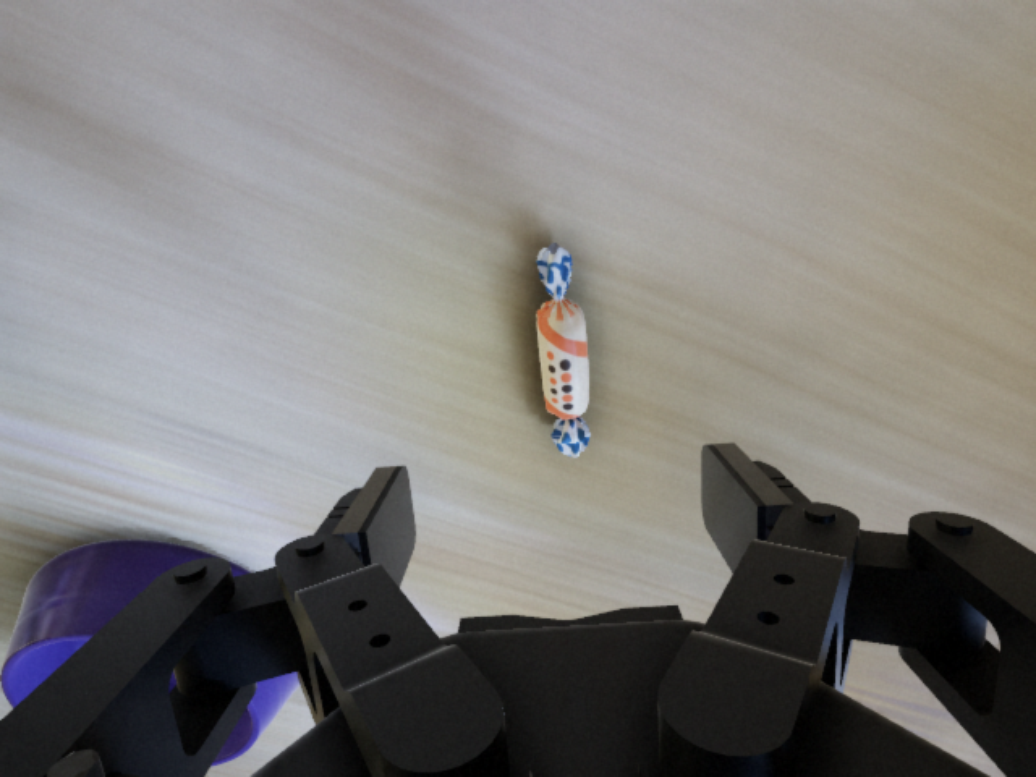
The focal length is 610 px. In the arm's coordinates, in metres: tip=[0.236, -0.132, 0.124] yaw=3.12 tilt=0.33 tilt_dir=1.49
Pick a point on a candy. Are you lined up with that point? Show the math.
Candy: at (567, 319)
Spot straight below the gripper: (550, 397)
Offset right in the image ≈ 0.005 m
Offset up in the image ≈ 0.026 m
Image right, in the arm's axes = (cos(yaw), sin(yaw)) = (cos(3.12), sin(3.12)) = (-1.000, 0.022)
Image up, in the arm's axes = (-sin(yaw), cos(yaw)) = (-0.022, -1.000)
Move = offset right × image right + offset up × image up = 0.005 × (-1.000, 0.022) + 0.026 × (-0.022, -1.000) = (-0.006, -0.026) m
Goal = tip + move = (0.236, -0.132) + (-0.006, -0.026) = (0.230, -0.158) m
Length of the move = √((-0.006)² + (-0.026)²) = 0.027 m
Lined up (within 0.02 m)? 0.027 ≥ 0.02, so no
